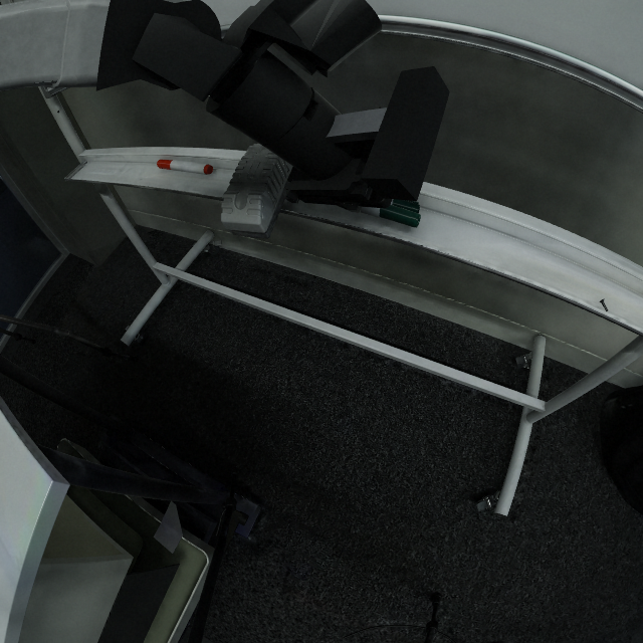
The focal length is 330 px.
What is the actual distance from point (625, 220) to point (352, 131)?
0.68 m

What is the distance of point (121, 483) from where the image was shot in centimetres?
35.7

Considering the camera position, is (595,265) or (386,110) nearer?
(386,110)

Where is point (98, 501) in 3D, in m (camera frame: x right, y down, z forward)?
(-0.568, 0.460, 0.617)

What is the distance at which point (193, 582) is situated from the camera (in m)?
0.55

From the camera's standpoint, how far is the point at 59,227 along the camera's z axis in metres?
1.18

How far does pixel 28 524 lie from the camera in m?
0.17

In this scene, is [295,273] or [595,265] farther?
[295,273]

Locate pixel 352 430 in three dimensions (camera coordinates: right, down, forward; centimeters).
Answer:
(8.7, 30.9, 89.7)

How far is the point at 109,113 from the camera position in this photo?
0.85 metres

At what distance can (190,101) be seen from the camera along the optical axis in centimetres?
71.7

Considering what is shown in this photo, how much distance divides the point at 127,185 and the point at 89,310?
3.357 ft

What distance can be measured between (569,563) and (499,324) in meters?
0.81

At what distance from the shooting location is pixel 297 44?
0.468 feet

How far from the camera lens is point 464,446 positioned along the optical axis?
833 mm

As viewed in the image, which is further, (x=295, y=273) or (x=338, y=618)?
(x=295, y=273)

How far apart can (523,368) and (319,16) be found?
108.4 cm
